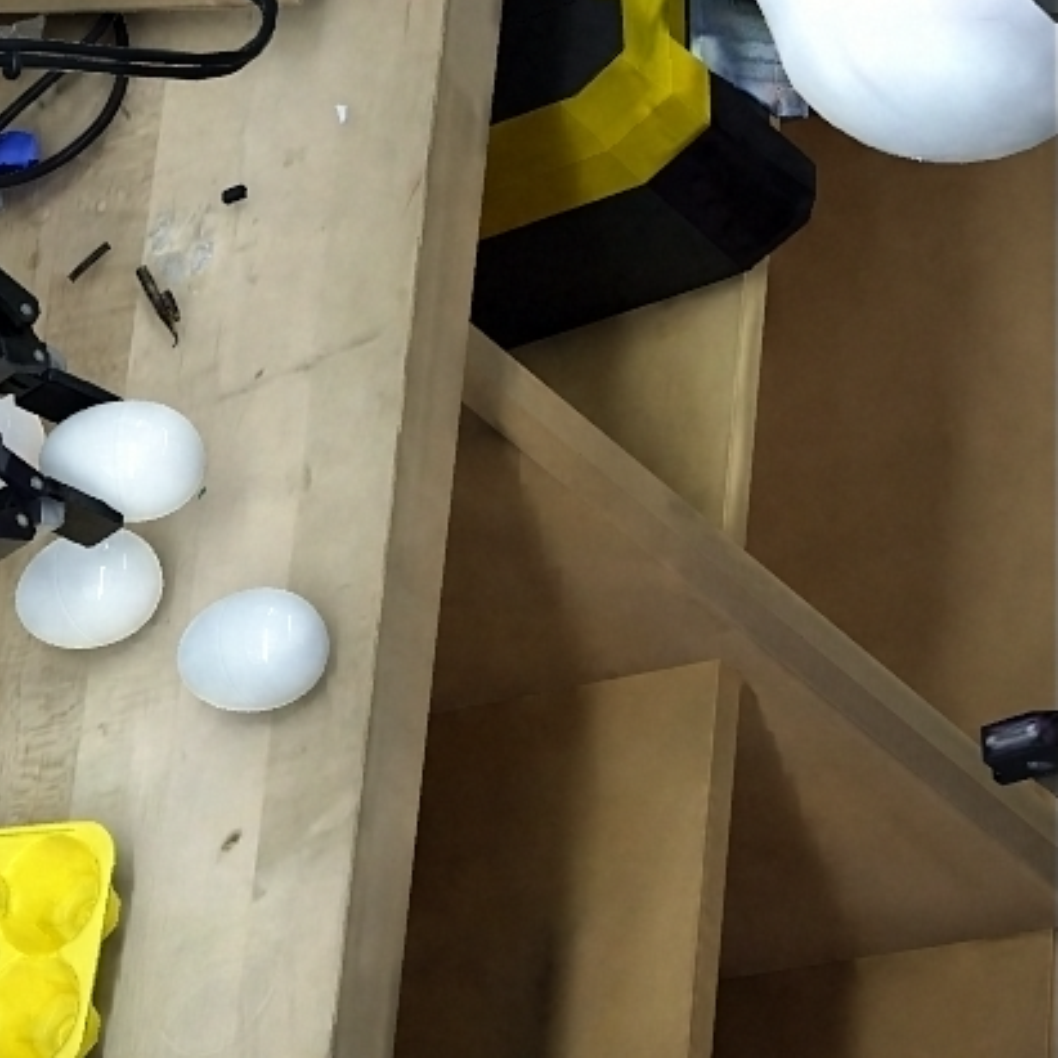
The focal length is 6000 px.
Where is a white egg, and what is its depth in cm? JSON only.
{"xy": [124, 464], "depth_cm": 221.9}
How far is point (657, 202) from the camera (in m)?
2.58
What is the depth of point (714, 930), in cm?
250.5
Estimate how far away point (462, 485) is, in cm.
244.7
